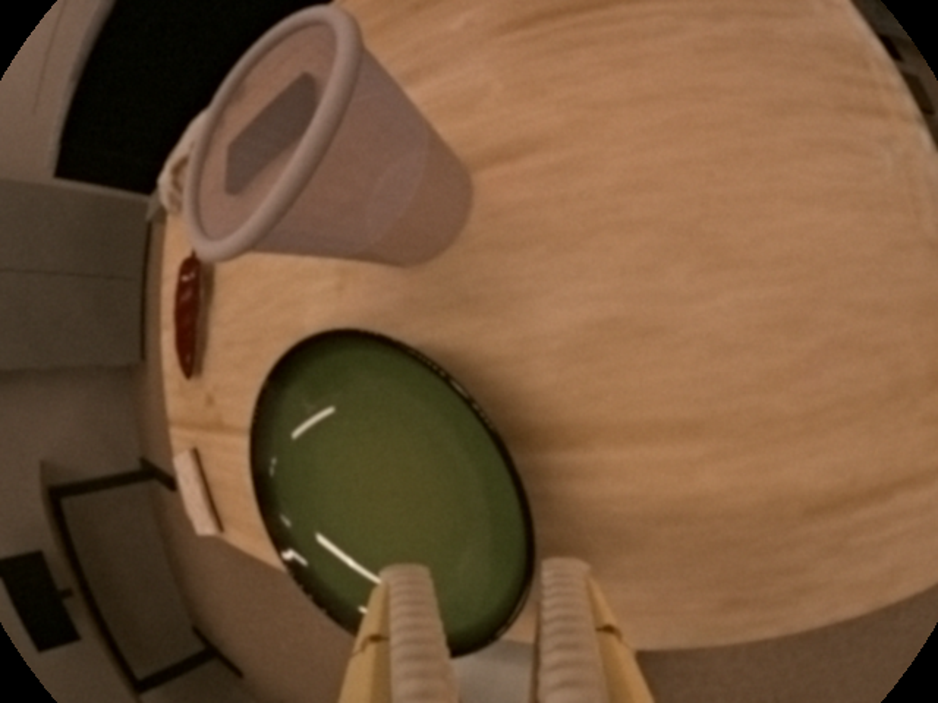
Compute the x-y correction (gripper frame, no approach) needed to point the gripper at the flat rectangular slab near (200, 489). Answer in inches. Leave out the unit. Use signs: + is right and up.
(-12.2, -2.9)
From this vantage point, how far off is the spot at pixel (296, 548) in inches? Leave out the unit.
8.7
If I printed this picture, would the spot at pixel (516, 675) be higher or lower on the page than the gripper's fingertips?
lower
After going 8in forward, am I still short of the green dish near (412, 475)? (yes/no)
no
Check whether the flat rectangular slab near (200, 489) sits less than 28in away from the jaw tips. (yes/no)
yes
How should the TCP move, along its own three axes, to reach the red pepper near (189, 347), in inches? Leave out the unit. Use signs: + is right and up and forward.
(-11.5, 3.5, 7.7)
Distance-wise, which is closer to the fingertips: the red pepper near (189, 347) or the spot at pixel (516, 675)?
red pepper near (189, 347)
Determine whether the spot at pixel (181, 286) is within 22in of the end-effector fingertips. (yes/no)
yes
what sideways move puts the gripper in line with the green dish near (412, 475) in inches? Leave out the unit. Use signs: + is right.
-1.5
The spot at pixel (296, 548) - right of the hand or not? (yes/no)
no
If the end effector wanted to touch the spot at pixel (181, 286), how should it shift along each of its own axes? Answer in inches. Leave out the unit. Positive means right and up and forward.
(-11.7, 5.9, 7.2)
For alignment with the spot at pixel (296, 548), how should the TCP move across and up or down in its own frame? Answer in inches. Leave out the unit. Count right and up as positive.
(-5.0, -2.2)
